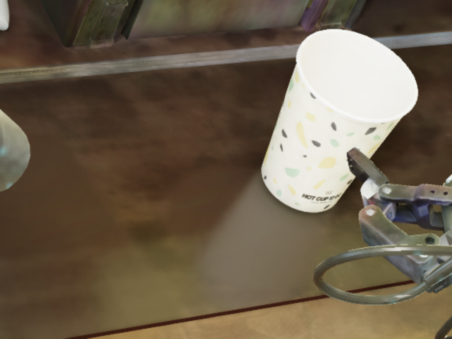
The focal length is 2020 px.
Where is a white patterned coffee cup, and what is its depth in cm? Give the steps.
Pixel: (337, 71)
Edges: (267, 187), (382, 44)
Size in pixels = √((382 - 267)² + (187 - 44)²) = 184 px
Physical size ≈ 13.0 cm
Distance from the camera = focal length × physical size / size in pixels = 2020 × 13.0 / 184 = 142.7 cm
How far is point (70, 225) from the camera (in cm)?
134.8
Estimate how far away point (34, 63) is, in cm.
143.3
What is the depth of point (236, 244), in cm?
139.1
